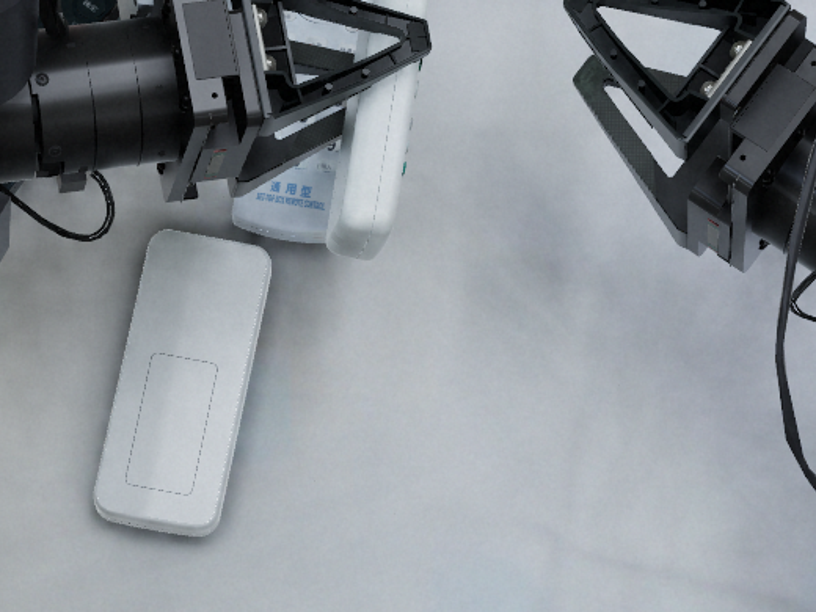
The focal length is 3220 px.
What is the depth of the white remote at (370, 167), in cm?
127.4
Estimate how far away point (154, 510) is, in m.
1.37
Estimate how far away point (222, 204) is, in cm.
143.1
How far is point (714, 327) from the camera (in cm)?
141.7
